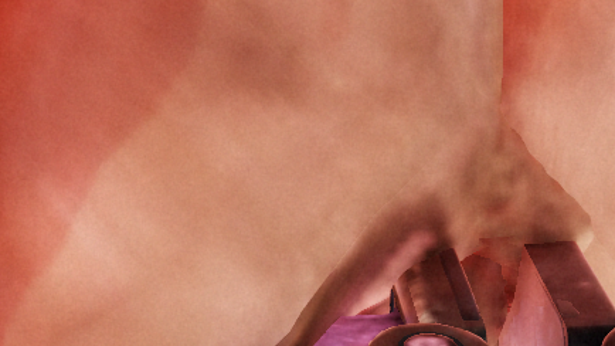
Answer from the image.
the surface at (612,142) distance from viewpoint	18.0cm
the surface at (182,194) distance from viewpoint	12.7cm
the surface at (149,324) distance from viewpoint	12.1cm
